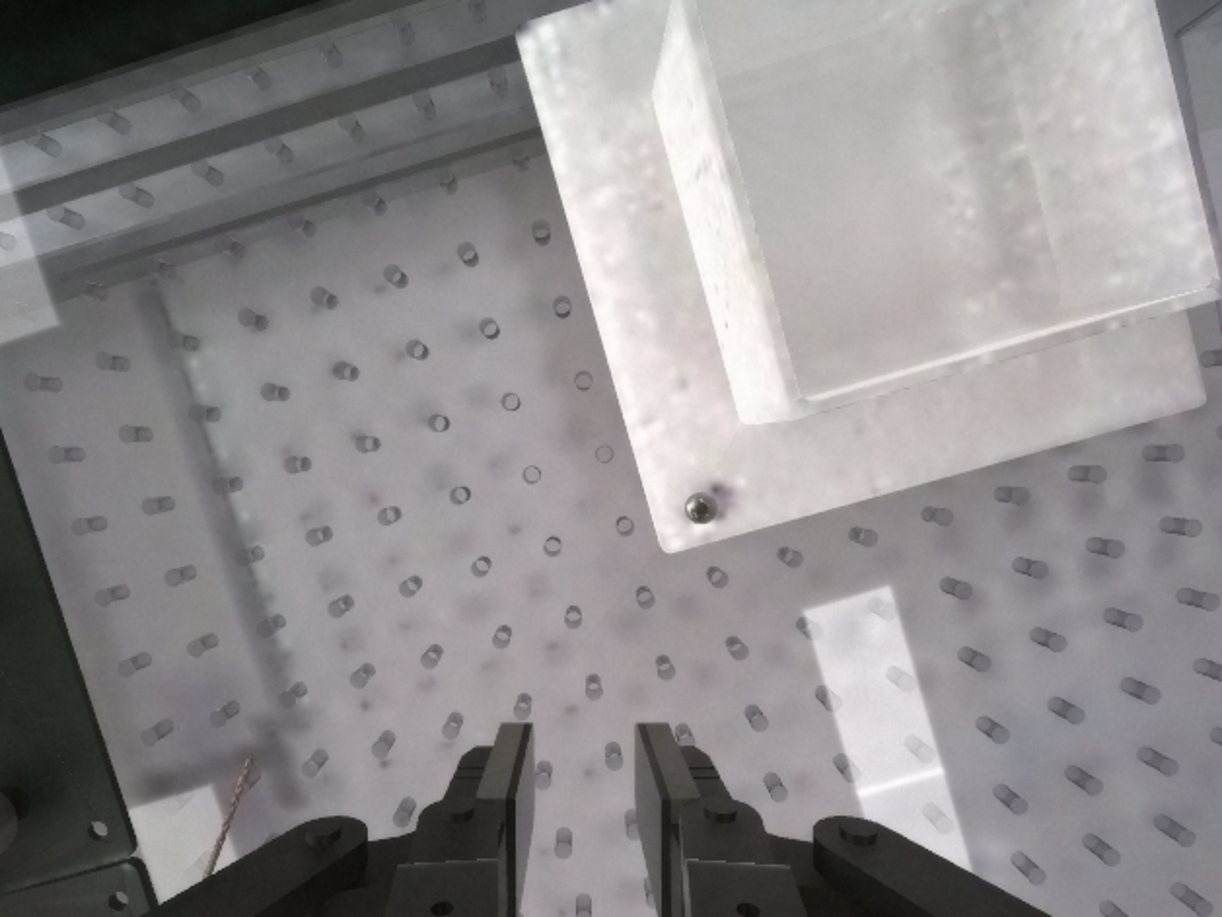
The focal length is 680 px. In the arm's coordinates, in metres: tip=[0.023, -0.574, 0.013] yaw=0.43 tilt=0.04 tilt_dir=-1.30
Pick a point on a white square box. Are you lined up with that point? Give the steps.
White square box: at (866, 228)
Going straight down, the gripper lands at: (582, 654)
Gap right in the image ≈ 0.089 m
Gap up in the image ≈ 0.135 m
Image right, in the arm's axes = (cos(yaw), sin(yaw)) = (cos(0.43), sin(0.43)) = (0.909, 0.417)
Image up, in the arm's axes = (-sin(yaw), cos(yaw)) = (-0.417, 0.909)
Move = gap right × image right + gap up × image up = 0.089 × (0.909, 0.417) + 0.135 × (-0.417, 0.909) = (0.025, 0.160) m
New position = tip + move = (0.023, -0.574) + (0.025, 0.160) = (0.048, -0.414) m
Length of the move = √(0.025² + 0.160²) = 0.162 m
Lined up (within 0.02 m)? 0.162 ≥ 0.02, so no
